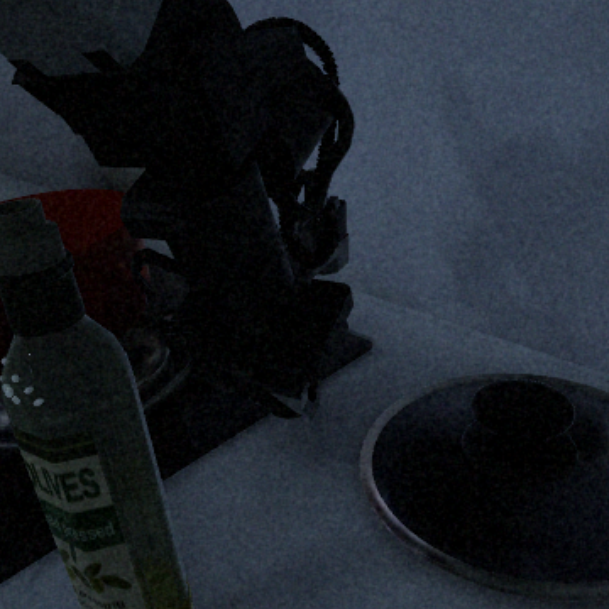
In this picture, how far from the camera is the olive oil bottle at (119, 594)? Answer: Approx. 26.5 cm
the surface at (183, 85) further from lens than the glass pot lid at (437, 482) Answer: No
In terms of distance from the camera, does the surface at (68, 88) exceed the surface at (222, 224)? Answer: No
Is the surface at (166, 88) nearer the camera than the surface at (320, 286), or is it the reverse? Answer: The surface at (166, 88)
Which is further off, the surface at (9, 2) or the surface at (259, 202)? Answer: The surface at (259, 202)
